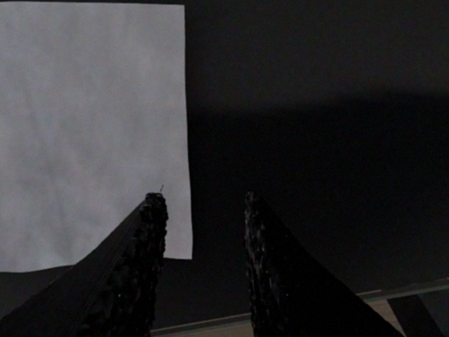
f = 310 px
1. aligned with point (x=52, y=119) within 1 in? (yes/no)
no
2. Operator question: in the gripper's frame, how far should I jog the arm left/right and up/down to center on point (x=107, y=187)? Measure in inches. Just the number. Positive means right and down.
(-1.6, 0.5)
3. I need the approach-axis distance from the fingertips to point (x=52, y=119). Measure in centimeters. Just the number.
2.7
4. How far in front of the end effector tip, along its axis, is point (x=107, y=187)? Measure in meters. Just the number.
0.024
